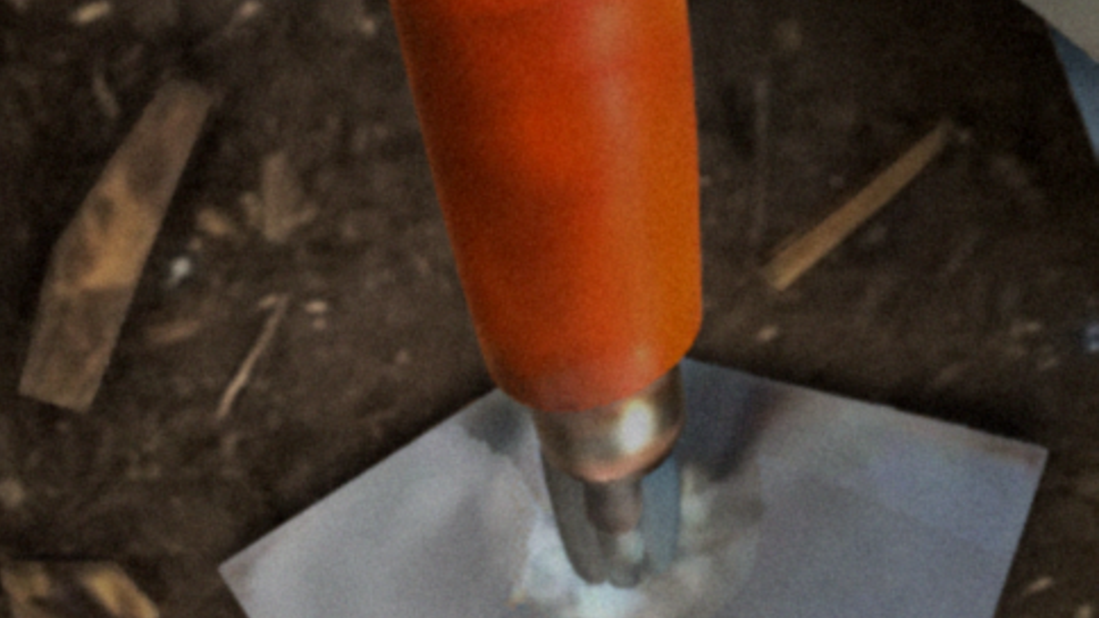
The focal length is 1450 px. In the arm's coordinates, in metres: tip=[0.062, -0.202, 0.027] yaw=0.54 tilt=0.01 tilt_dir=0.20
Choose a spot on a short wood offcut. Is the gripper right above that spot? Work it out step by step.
Short wood offcut: pixel (73, 273)
Spot straight below the gripper: (513, 374)
Offset right in the image ≈ -0.060 m
Offset up in the image ≈ -0.003 m
Image right, in the arm's axes = (cos(yaw), sin(yaw)) = (cos(0.54), sin(0.54)) = (0.858, 0.514)
Image up, in the arm's axes = (-sin(yaw), cos(yaw)) = (-0.514, 0.858)
Move = offset right × image right + offset up × image up = -0.060 × (0.858, 0.514) + (-0.003) × (-0.514, 0.858) = (-0.050, -0.033) m
Target = tip + move = (0.062, -0.202) + (-0.050, -0.033) = (0.012, -0.235) m
Length of the move = √((-0.050)² + (-0.033)²) = 0.060 m
Lined up (within 0.02 m)? 0.060 ≥ 0.02, so no
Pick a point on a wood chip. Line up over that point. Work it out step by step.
Wood chip: pixel (112, 610)
Spot straight below the gripper: (513, 374)
Offset right in the image ≈ -0.064 m
Offset up in the image ≈ -0.062 m
Image right, in the arm's axes = (cos(yaw), sin(yaw)) = (cos(0.54), sin(0.54)) = (0.858, 0.514)
Image up, in the arm's axes = (-sin(yaw), cos(yaw)) = (-0.514, 0.858)
Move = offset right × image right + offset up × image up = -0.064 × (0.858, 0.514) + (-0.062) × (-0.514, 0.858) = (-0.023, -0.086) m
Target = tip + move = (0.062, -0.202) + (-0.023, -0.086) = (0.039, -0.288) m
Length of the move = √((-0.023)² + (-0.086)²) = 0.089 m
Lined up before moving (within 0.02 m)? 0.089 ≥ 0.02, so no
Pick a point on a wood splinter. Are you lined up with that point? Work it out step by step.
Wood splinter: pixel (938, 135)
Spot straight below the gripper: (513, 374)
Offset right in the image ≈ 0.064 m
Offset up in the image ≈ 0.009 m
Image right, in the arm's axes = (cos(yaw), sin(yaw)) = (cos(0.54), sin(0.54)) = (0.858, 0.514)
Image up, in the arm's axes = (-sin(yaw), cos(yaw)) = (-0.514, 0.858)
Move = offset right × image right + offset up × image up = 0.064 × (0.858, 0.514) + 0.009 × (-0.514, 0.858) = (0.050, 0.041) m
Target = tip + move = (0.062, -0.202) + (0.050, 0.041) = (0.112, -0.161) m
Length of the move = √(0.050² + 0.041²) = 0.065 m
Lined up (within 0.02 m)? 0.065 ≥ 0.02, so no
